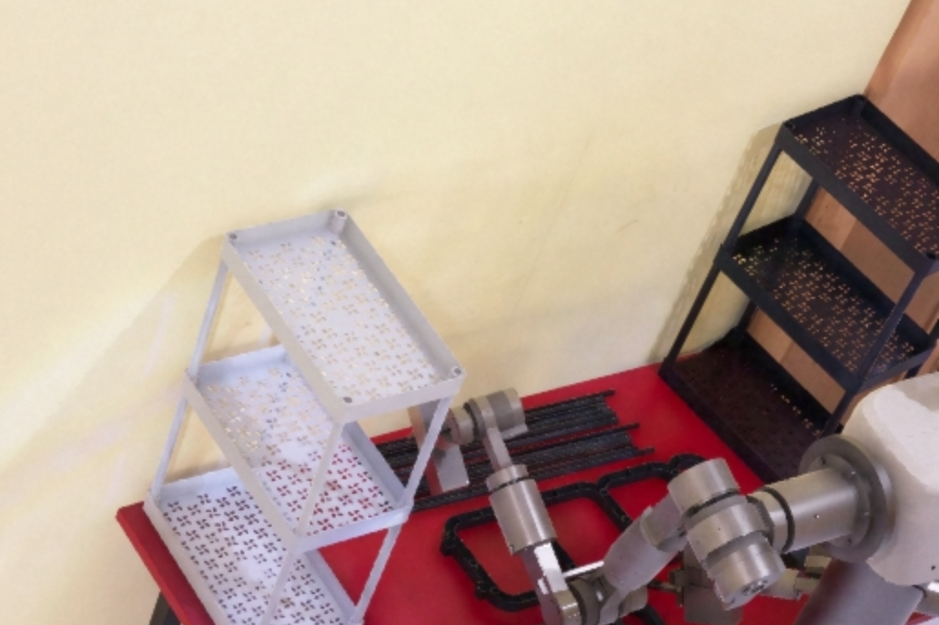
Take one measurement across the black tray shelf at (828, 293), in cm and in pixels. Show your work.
Physical size ≈ 62.7 cm
Edge pixels: (744, 460), (909, 135)
Size in the image = √((909 - 744)² + (460 - 135)²) = 364 px
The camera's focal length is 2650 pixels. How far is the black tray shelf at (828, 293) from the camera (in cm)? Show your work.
Depth = focal length · physical size / size in the image = 2650 · 62.7 / 364 = 456.5 cm
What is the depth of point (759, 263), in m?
4.519
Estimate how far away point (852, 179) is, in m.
4.278
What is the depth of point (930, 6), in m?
4.242
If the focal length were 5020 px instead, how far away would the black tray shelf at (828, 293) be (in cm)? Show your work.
Depth = focal length · physical size / size in the image = 5020 · 62.7 / 364 = 864.7 cm
